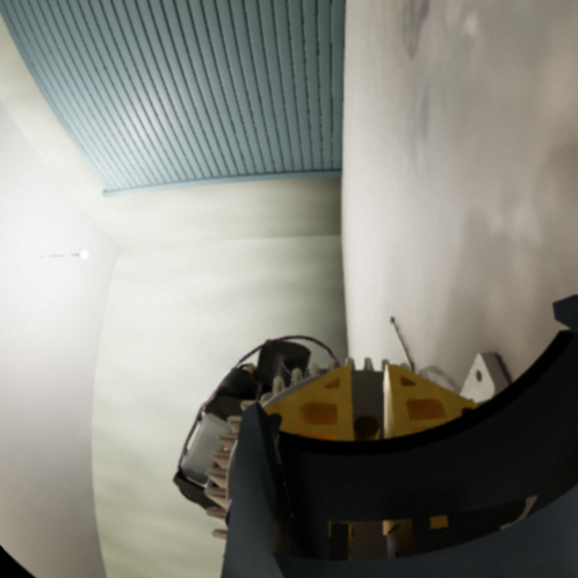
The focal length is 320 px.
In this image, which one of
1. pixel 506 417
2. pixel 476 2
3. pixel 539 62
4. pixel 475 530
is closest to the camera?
pixel 506 417

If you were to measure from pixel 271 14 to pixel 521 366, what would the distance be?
191.2 cm

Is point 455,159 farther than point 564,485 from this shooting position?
Yes

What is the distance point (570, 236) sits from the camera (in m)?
0.096

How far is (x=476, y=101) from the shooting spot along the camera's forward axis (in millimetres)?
163

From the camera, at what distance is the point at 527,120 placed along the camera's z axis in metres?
0.112

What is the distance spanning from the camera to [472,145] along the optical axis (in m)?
0.183

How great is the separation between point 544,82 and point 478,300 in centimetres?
15.6

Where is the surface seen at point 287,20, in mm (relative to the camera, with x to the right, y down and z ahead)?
(-90, -1453, 1298)

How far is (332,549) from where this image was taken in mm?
46

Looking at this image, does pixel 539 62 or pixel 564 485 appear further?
pixel 539 62

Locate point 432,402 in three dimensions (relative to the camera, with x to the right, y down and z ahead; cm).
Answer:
(4.1, 3.6, 8.5)

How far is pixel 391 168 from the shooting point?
19.07 inches

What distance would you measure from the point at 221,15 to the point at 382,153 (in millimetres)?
1543

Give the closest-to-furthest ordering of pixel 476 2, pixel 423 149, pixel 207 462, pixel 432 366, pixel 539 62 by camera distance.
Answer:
1. pixel 539 62
2. pixel 476 2
3. pixel 423 149
4. pixel 432 366
5. pixel 207 462

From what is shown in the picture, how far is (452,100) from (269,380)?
16.21 inches

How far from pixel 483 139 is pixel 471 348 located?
15.9cm

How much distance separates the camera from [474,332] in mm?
212

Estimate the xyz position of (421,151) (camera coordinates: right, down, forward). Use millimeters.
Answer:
(146, -154, 308)

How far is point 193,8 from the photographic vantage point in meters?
1.220

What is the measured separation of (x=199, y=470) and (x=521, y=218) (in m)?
0.594

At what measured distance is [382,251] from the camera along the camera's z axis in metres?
0.645

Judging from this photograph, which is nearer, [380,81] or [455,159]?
[455,159]
